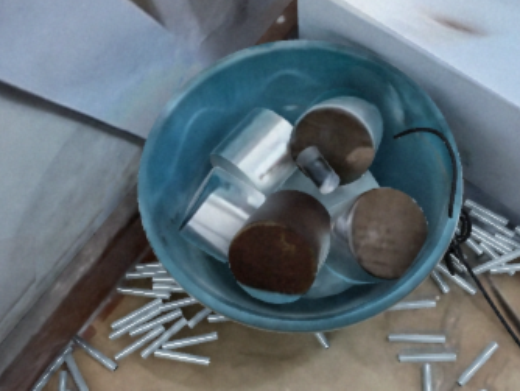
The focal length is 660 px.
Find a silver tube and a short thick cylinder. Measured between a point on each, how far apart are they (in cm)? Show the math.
Silver tube: at (432, 357), depth ≈ 35.5 cm
Short thick cylinder: at (391, 217), depth ≈ 33.7 cm
Gap across the image ≈ 8.1 cm
Depth gap = 35.5 - 33.7 = 1.8 cm
Total distance = √(gap across the image² + depth gap²) = √(8.1² + 1.8²) = 8.3 cm
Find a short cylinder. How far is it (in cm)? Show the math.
Position in the image: (282, 234)
Edge pixels: (254, 297), (306, 193)
Span in pixels = √((306 - 254)² + (297 - 193)²) = 116 px
Real span ≈ 6.1 cm
Depth = focal length · real span / span in pixels = 660 · 6.1 / 116 = 34.7 cm
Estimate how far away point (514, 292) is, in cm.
37.3
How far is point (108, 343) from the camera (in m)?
0.371
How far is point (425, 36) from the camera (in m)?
0.344
